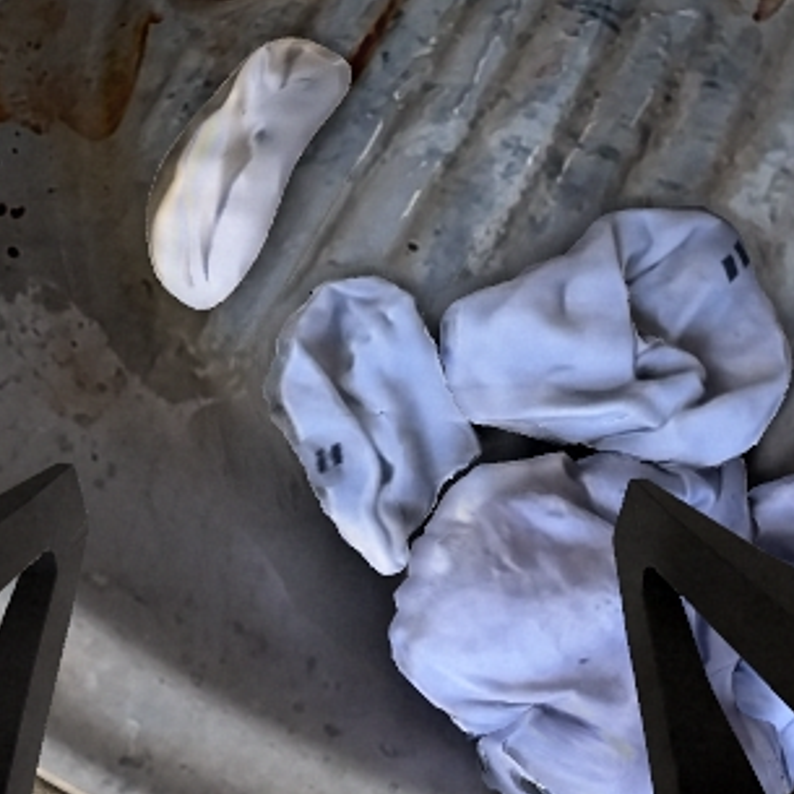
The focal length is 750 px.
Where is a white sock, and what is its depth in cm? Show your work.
Location: (206, 183)
Edges: (166, 286), (302, 39)
Apparent size = sqrt((302 - 166)**2 + (286 - 39)**2) = 282 px
Physical size ~ 11.7 cm
Depth = focal length * physical size / apparent size = 750 * 11.7 / 282 = 31.1 cm
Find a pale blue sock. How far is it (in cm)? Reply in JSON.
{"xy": [649, 287], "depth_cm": 26.9}
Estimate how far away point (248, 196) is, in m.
0.296
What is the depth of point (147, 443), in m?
0.289
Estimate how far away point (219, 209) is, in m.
0.291
